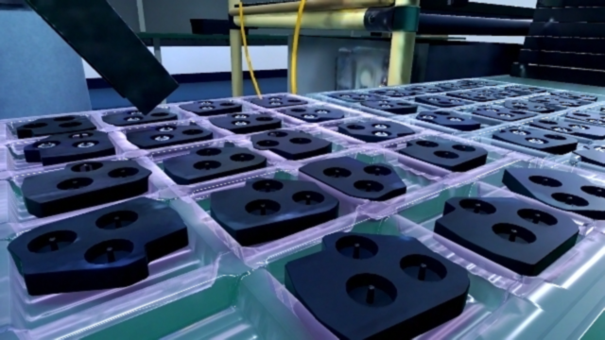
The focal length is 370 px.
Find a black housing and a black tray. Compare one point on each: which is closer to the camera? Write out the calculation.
Black housing: at (402, 284), depth: about 9.8 cm
Black tray: at (585, 48), depth: about 57.9 cm
Depths: 9.8 < 57.9
Closer: black housing
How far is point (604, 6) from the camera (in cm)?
56.6
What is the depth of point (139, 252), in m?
0.109
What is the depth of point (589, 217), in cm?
14.4
